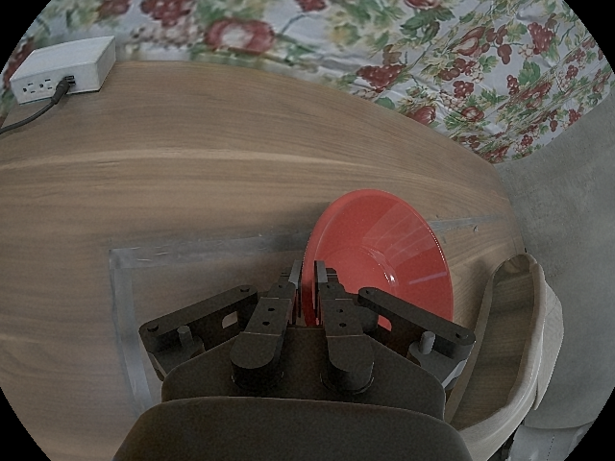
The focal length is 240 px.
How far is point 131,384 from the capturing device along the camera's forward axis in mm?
120

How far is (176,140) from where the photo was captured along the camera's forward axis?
205 mm

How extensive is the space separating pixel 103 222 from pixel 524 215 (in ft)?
4.23

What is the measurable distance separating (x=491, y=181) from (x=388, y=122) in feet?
2.00

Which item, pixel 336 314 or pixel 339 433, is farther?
pixel 336 314

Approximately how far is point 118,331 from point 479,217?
2.284 feet

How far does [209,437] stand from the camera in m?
0.02

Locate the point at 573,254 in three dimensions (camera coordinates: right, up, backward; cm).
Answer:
(109.7, -9.7, -53.1)

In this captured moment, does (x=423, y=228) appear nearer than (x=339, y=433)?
No

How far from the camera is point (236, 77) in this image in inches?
10.75

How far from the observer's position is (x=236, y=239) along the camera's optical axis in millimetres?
204

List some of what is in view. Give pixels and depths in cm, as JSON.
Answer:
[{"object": "white power socket box", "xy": [91, 69], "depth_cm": 13.8}]

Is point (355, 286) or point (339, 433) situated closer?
point (339, 433)

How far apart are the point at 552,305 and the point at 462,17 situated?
504mm

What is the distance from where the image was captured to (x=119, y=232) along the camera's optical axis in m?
0.15

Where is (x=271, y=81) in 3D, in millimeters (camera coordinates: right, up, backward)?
(-53, 221, -301)

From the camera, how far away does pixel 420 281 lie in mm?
213

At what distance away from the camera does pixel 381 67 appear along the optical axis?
328mm
